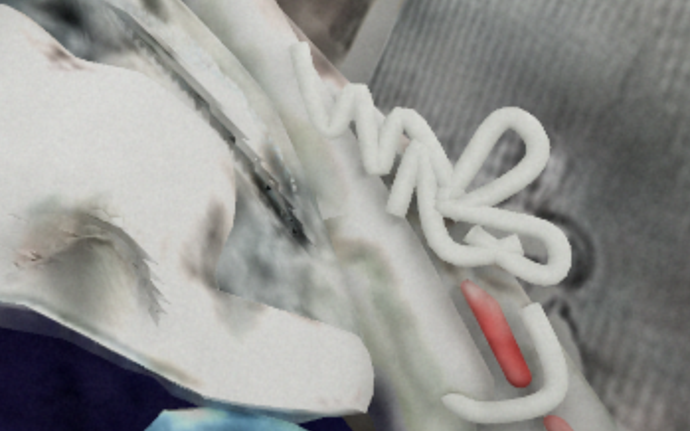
the white cloth at 109,186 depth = 21.8 centimetres
distance between the point at 588,196 and the white cloth at 109,186 = 14.0 centimetres
the point at 623,135 z-depth = 31.6 centimetres
